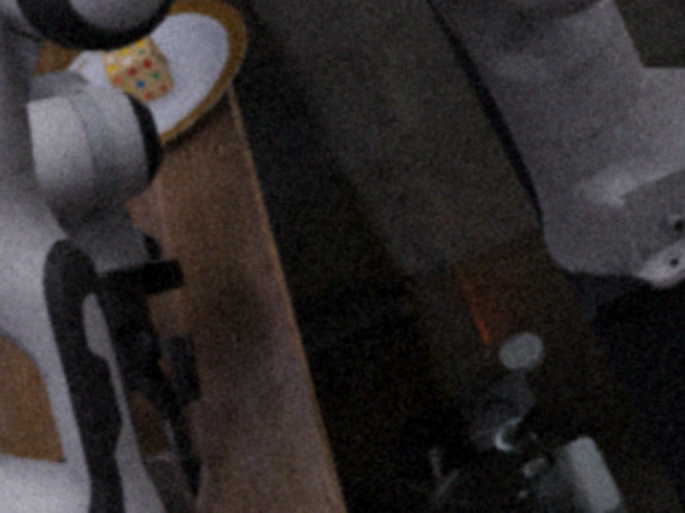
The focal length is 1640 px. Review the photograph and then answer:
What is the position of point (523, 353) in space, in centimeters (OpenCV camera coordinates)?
(22.6, 12.3, 210.3)

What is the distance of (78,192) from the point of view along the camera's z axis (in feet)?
4.221

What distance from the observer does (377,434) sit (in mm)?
2557

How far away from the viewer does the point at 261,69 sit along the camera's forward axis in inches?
95.29

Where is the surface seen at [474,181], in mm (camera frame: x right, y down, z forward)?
(207, -118, 2629)

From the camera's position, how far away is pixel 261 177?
2.540 m

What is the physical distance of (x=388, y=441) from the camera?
2.538 meters

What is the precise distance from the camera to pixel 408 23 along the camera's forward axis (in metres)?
2.423

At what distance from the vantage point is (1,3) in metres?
0.965

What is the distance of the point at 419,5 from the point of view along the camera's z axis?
2.409m

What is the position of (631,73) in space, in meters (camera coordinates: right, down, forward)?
(0.213, -0.136, 1.251)

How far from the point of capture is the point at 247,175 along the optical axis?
1.671 m
